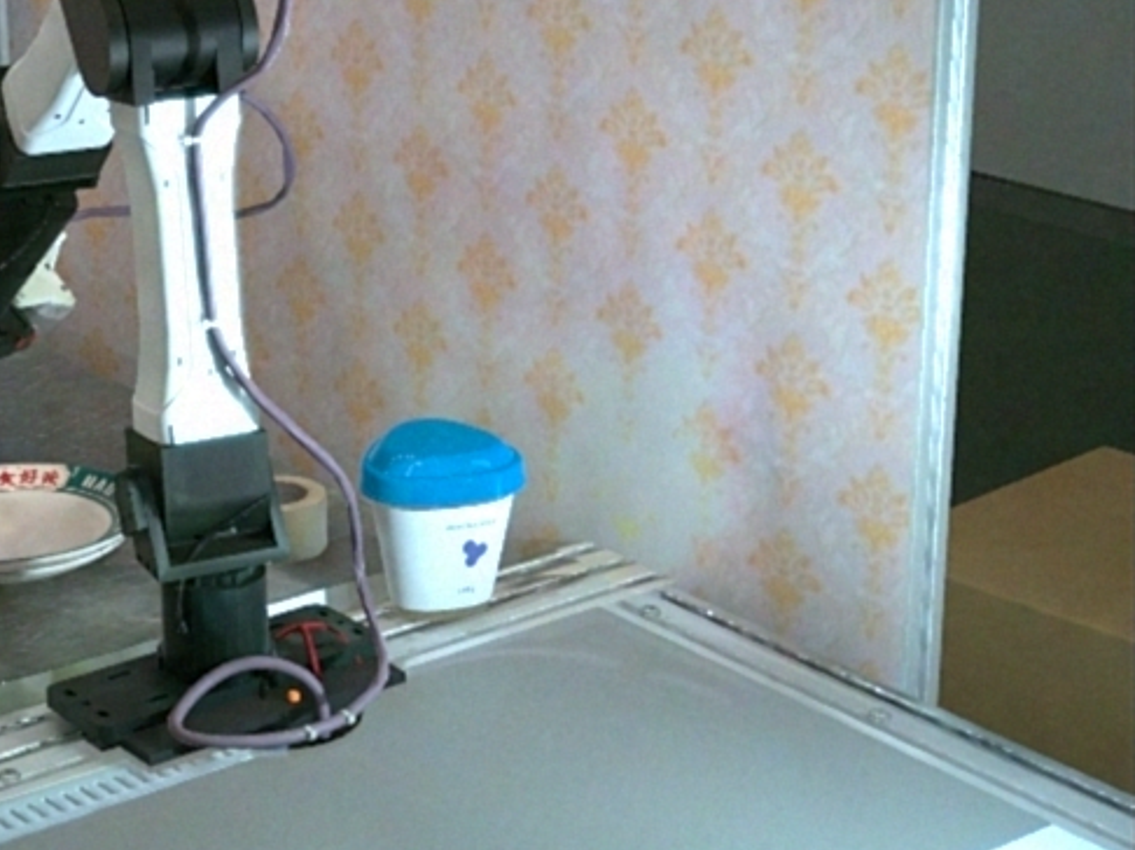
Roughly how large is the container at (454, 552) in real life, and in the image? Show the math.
Actual size ≈ 7.2 cm
Edges: (383, 561), (499, 557)
Size in the image = √((499 − 383)² + (561 − 557)²) = 116 px
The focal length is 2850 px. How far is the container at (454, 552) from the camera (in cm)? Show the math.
Distance from the camera = focal length × actual size / size in the image = 2850 × 7.2 / 116 = 176.9 cm
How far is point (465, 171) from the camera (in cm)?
191.6
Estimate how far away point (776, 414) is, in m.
1.713
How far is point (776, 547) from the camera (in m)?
1.736
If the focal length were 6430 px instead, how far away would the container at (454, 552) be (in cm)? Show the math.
Distance from the camera = focal length × actual size / size in the image = 6430 × 7.2 / 116 = 399.1 cm
